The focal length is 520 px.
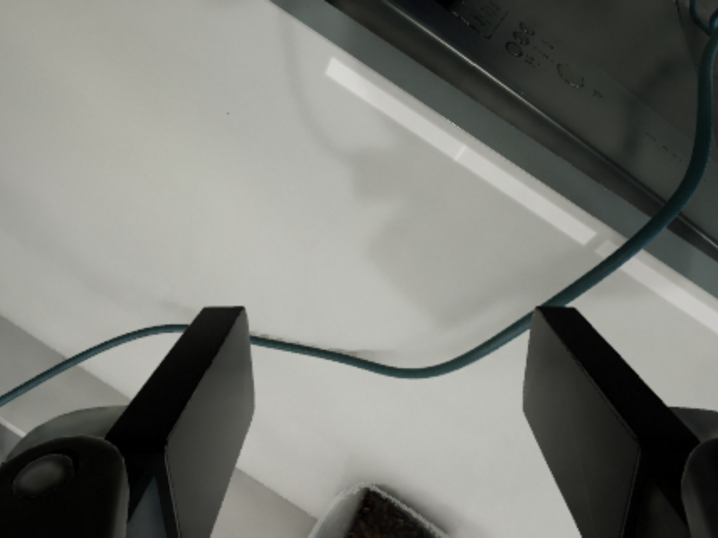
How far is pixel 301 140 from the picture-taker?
33.2 cm

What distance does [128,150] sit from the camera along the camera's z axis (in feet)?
1.32

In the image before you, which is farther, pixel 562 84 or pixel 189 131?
pixel 189 131

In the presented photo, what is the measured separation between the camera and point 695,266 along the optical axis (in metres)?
0.30

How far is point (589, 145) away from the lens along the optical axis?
1.026ft

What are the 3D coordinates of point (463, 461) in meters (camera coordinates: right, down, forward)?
(0.097, 0.180, 0.483)

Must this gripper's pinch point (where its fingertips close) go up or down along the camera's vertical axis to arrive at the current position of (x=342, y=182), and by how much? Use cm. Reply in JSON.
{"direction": "up", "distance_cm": 7.1}

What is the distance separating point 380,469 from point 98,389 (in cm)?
40.1

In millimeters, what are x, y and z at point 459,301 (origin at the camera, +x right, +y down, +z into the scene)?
(71, 23, 363)

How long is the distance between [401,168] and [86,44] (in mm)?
233

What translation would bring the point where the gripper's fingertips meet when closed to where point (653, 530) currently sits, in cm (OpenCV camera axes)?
(2.6, 1.2, -4.2)

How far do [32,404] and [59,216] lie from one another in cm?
29.7

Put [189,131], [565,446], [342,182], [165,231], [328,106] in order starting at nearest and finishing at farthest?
[565,446] < [328,106] < [342,182] < [189,131] < [165,231]

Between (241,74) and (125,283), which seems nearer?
(241,74)

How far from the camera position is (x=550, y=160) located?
11.97 inches

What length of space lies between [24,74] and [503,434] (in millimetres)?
474

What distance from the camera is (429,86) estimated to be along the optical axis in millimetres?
299

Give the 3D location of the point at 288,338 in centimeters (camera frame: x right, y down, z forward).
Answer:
(-6.4, 6.4, 47.3)

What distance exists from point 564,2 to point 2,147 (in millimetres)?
515

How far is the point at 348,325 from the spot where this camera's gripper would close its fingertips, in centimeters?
33.4

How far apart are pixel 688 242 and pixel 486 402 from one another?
0.19m

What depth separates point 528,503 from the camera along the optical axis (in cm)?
48.3

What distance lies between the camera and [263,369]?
52.3cm

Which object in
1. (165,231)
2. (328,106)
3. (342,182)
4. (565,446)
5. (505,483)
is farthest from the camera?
(505,483)

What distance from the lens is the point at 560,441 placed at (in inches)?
2.96

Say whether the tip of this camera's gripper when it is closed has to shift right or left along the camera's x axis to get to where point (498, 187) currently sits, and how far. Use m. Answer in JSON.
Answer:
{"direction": "right", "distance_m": 0.076}

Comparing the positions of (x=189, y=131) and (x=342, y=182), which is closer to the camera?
(x=342, y=182)
